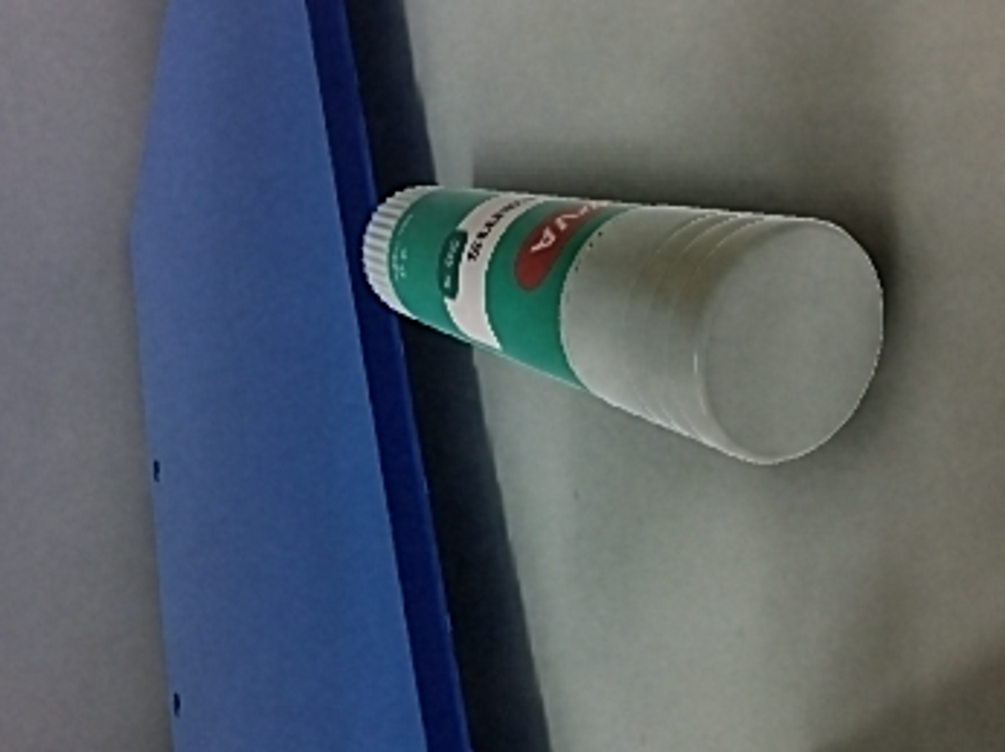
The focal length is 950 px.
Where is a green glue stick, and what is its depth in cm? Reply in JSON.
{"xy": [506, 251], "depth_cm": 10.0}
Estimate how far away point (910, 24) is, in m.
0.078
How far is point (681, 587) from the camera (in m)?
0.107
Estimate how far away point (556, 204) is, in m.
0.100
